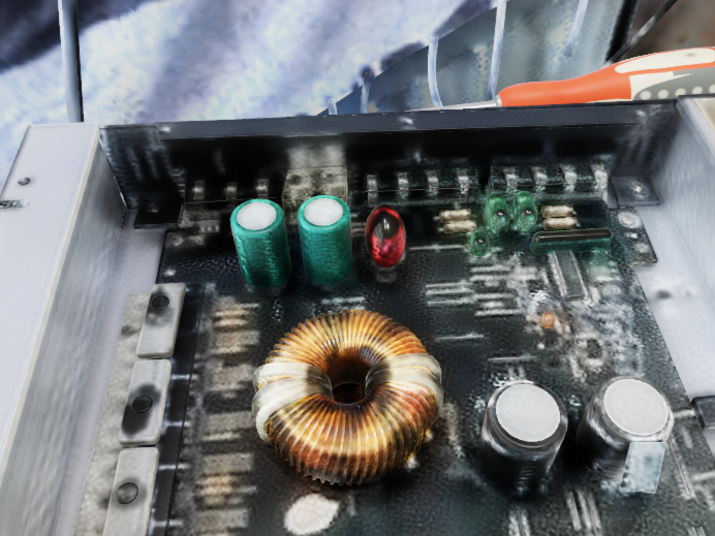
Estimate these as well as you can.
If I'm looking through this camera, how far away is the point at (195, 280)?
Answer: Roughly 234 millimetres.
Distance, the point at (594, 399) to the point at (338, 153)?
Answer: Roughly 124 millimetres.
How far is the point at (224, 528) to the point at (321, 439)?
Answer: Roughly 37 millimetres.
